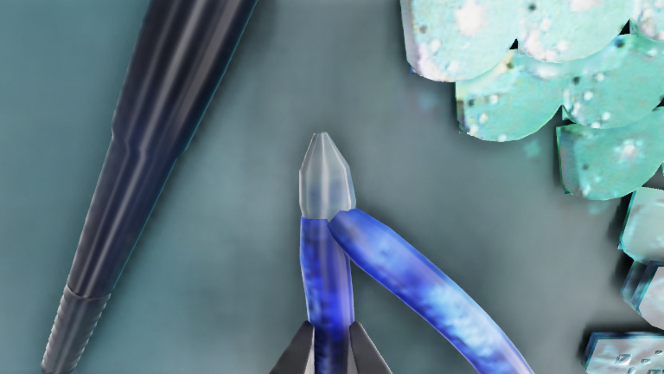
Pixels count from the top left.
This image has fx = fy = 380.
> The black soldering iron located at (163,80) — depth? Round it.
Somewhere near 0.08 meters.
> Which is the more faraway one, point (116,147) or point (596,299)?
Looks like point (596,299).
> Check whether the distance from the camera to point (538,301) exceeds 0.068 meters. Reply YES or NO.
YES
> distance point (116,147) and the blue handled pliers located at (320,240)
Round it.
approx 0.05 meters
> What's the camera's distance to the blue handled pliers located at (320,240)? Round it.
About 0.09 meters from the camera.
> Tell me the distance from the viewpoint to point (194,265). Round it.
I'd say 0.12 meters.
